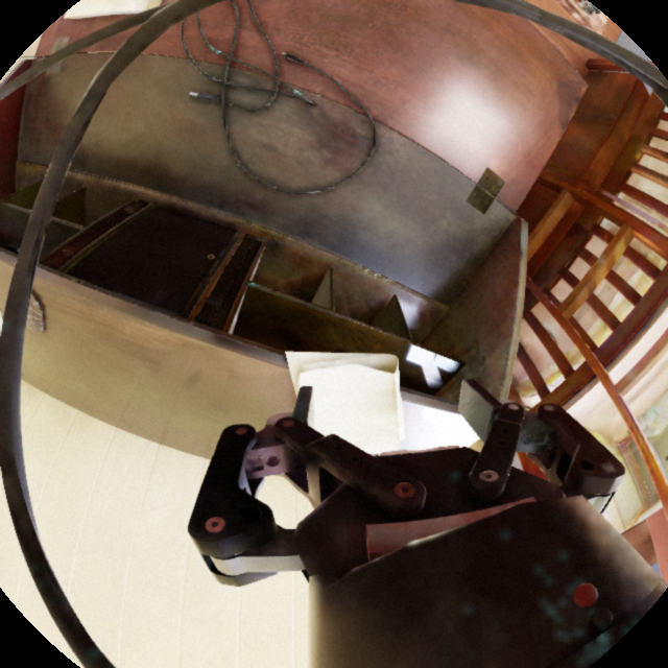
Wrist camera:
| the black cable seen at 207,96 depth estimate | 271mm |
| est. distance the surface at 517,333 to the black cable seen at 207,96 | 555mm |
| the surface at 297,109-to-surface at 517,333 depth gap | 60mm |
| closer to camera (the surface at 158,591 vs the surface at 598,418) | the surface at 158,591 |
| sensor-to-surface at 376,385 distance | 269mm |
